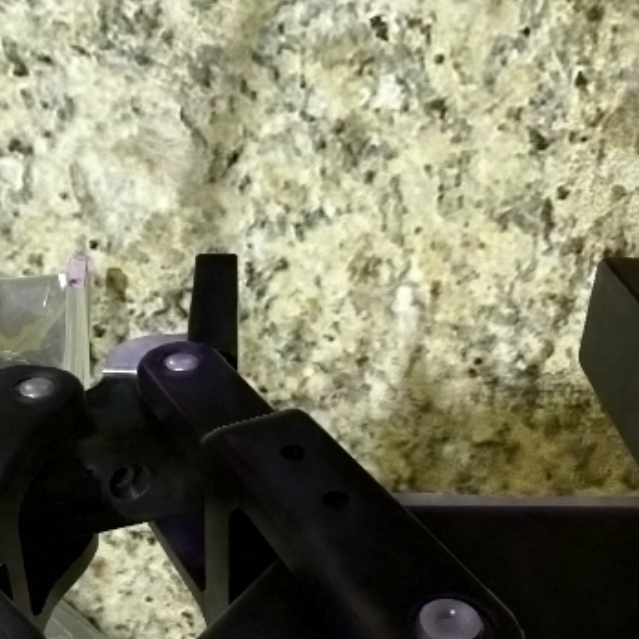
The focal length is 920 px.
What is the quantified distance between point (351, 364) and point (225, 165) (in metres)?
0.10

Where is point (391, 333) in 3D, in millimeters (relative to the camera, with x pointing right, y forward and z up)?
(31, 401, -6)

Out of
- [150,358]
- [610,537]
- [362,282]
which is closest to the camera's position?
[610,537]

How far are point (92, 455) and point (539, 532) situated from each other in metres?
0.06

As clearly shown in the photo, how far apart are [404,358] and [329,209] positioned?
0.07 meters

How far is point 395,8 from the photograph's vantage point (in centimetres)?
36.1

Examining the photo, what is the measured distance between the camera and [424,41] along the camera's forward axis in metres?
0.37

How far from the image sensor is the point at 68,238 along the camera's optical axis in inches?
14.67

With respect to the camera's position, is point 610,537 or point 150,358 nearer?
point 610,537

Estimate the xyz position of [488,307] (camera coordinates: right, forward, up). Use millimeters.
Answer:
(72, 402, 5)

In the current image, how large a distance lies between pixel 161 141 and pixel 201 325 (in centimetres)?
24.5

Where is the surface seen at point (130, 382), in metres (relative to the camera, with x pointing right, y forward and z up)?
(-0.026, 0.126, -0.009)

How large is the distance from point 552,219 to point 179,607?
245 millimetres

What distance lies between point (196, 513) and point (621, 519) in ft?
0.19

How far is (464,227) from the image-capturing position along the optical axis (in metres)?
0.39

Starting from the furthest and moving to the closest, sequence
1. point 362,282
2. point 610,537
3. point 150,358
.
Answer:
point 362,282 → point 150,358 → point 610,537

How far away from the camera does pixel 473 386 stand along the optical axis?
413 mm

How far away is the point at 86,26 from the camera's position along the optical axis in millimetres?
349

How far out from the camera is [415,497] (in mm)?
102

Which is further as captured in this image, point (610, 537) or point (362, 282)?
point (362, 282)

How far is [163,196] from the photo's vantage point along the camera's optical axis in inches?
14.65

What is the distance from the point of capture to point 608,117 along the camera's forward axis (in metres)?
0.38
